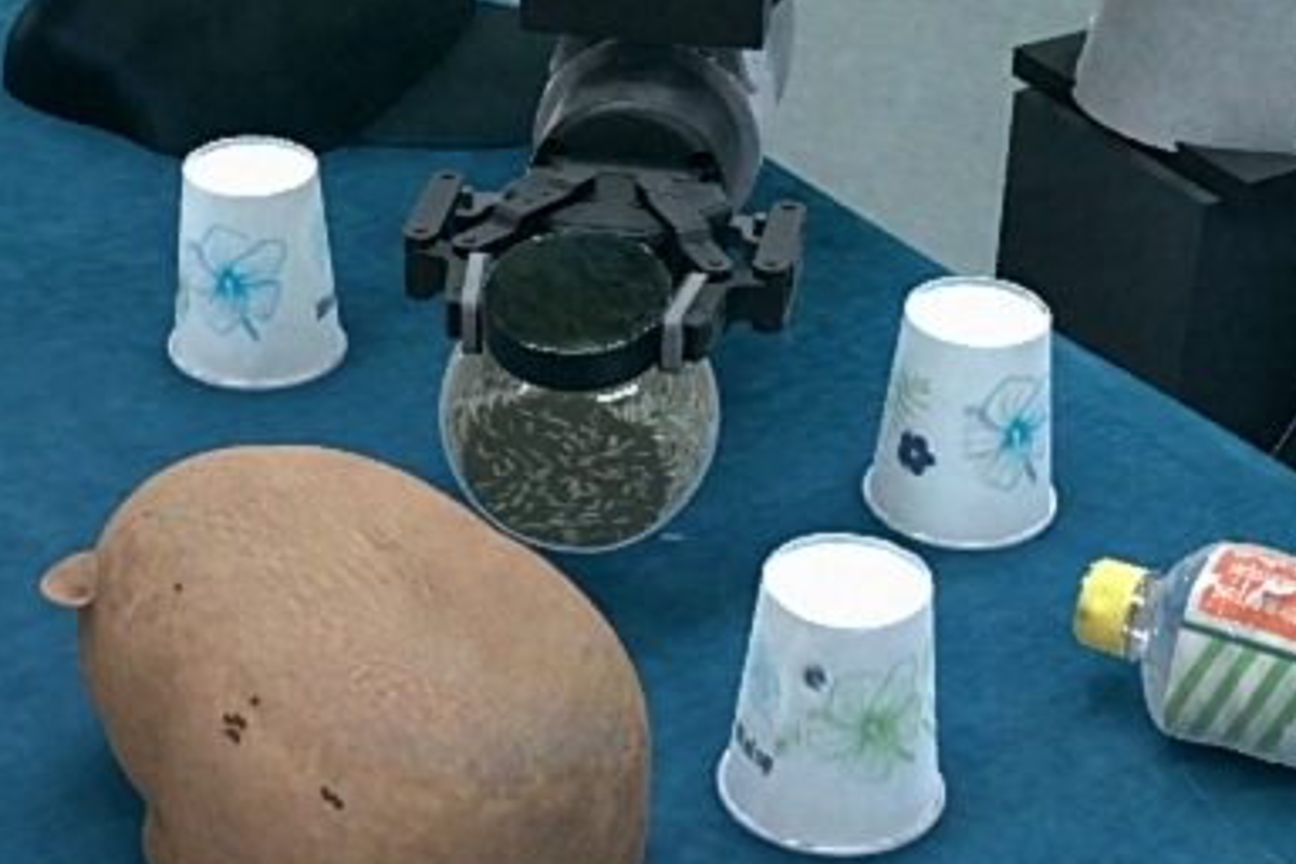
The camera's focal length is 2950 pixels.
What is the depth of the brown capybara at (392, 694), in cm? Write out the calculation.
Physical size ≈ 14.8 cm
Edge pixels: (141, 793), (600, 613)
Apparent size = sqrt((600 - 141)^2 + (793 - 613)^2) = 493 px
Depth = focal length * physical size / apparent size = 2950 * 14.8 / 493 = 88.6 cm
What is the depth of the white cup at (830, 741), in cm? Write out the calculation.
Physical size ≈ 10.2 cm
Edge pixels: (830, 534), (830, 857)
Apparent size = 857 - 534 = 323 px
Depth = focal length * physical size / apparent size = 2950 * 10.2 / 323 = 93.2 cm
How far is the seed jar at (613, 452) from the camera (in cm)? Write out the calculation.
Physical size ≈ 9.3 cm
Edge pixels: (442, 437), (711, 461)
Apparent size = sqrt((711 - 442)^2 + (461 - 437)^2) = 270 px
Depth = focal length * physical size / apparent size = 2950 * 9.3 / 270 = 101.6 cm
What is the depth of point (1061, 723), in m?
0.99
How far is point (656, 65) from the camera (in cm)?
109.9
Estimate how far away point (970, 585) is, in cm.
106.4
